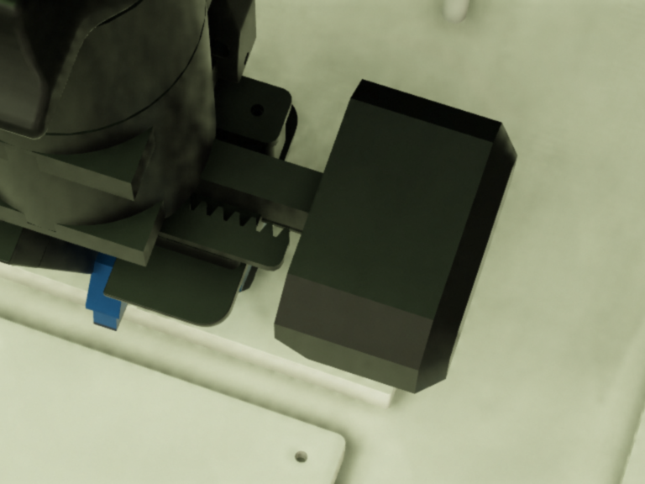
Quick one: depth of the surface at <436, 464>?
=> 65.6 cm
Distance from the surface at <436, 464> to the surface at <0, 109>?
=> 26.5 cm
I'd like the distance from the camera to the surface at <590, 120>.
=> 71.7 cm
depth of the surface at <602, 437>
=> 66.4 cm
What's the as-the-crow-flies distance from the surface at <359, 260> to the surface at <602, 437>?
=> 16.1 cm
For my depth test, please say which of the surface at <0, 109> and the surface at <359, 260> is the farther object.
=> the surface at <359, 260>
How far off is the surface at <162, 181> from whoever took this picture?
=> 51.8 cm
